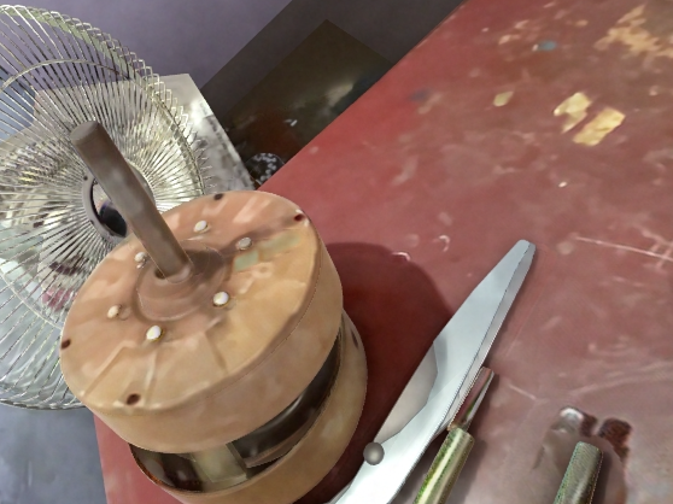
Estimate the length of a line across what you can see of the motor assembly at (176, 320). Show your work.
Physical span ≈ 14.5 cm
Edges: (66, 316), (356, 329)
Span in pixels = √((356 − 66)² + (329 − 316)²) = 290 px
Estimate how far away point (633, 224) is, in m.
0.234
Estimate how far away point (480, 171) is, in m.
0.294
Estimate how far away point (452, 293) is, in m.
0.268
